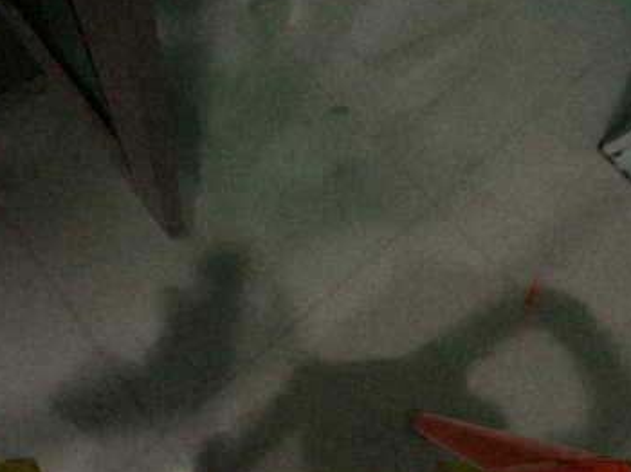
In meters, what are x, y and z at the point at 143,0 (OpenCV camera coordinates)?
(-0.089, -0.120, 0.210)

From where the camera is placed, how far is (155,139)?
31.7 centimetres

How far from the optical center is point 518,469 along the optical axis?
32.0cm

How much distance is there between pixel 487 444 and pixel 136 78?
1.477ft

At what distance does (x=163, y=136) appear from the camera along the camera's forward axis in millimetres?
320

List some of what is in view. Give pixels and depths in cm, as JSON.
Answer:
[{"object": "glass cabinet door", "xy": [100, 11], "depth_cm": 21.8}]

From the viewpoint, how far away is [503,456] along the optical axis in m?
0.41

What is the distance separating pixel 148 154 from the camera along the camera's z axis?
32.7cm

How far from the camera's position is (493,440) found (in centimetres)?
44.1

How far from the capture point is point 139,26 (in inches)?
8.69

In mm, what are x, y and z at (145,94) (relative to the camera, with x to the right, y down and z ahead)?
(-112, -92, 267)

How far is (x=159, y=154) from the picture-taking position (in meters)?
0.34
